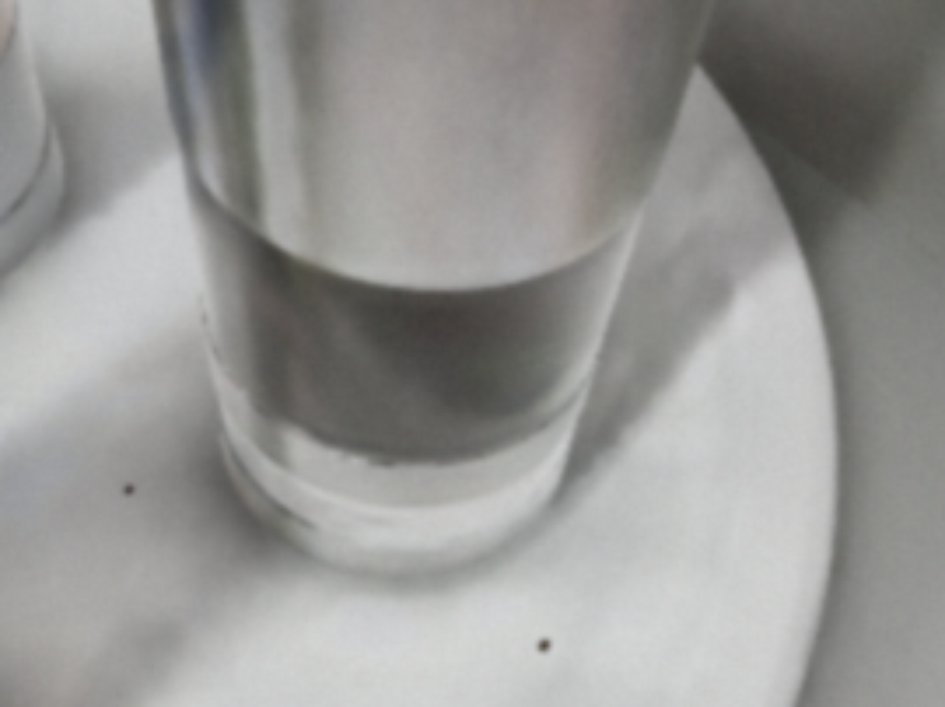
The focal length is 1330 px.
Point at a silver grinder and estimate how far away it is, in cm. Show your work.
Location: (432, 470)
Opposite edges: (207, 353), (584, 398)
Span in pixels = sqrt((584 - 207)^2 + (398 - 353)^2) = 380 px
Real span: about 4.4 cm
Distance from the camera = focal length * real span / span in pixels = 1330 * 4.4 / 380 = 15.4 cm
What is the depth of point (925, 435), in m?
0.216
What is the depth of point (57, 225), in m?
0.199
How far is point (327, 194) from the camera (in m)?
0.111
